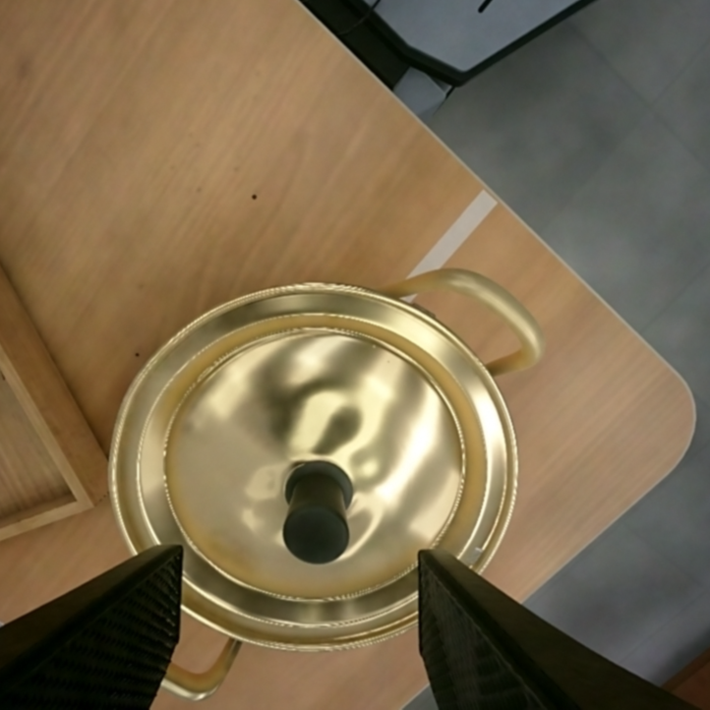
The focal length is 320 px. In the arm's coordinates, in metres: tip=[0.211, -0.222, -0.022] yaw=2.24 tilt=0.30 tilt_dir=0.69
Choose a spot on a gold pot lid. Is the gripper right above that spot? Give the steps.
Gold pot lid: pixel (346, 468)
Going straight down, the gripper lands at: (305, 457)
Offset right in the picture ≈ 0.017 m
Offset up in the picture ≈ -0.006 m
Picture right, in the arm's axes = (cos(yaw), sin(yaw)) = (cos(2.24), sin(2.24)) = (-0.620, 0.784)
Picture up, in the arm's axes = (-sin(yaw), cos(yaw)) = (-0.784, -0.620)
Move = offset right × picture right + offset up × picture up = 0.017 × (-0.620, 0.784) + (-0.006) × (-0.784, -0.620) = (-0.006, 0.017) m
Goal = tip + move = (0.211, -0.222) + (-0.006, 0.017) = (0.205, -0.205) m
Length of the move = √((-0.006)² + 0.017²) = 0.018 m
Lined up (within 0.02 m)? 0.018 < 0.02, so yes
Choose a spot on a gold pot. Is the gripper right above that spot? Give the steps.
Gold pot: pixel (518, 316)
Going straight down, the gripper lands at: (305, 457)
Offset right in the picture ≈ 0.069 m
Offset up in the picture ≈ 0.059 m
Picture right, in the arm's axes = (cos(yaw), sin(yaw)) = (cos(2.24), sin(2.24)) = (-0.620, 0.784)
Picture up, in the arm's axes = (-sin(yaw), cos(yaw)) = (-0.784, -0.620)
Move = offset right × picture right + offset up × picture up = 0.069 × (-0.620, 0.784) + 0.059 × (-0.784, -0.620) = (-0.089, 0.018) m
Goal = tip + move = (0.211, -0.222) + (-0.089, 0.018) = (0.122, -0.204) m
Length of the move = √((-0.089)² + 0.018²) = 0.091 m
Lined up (within 0.02 m)? 0.091 ≥ 0.02, so no
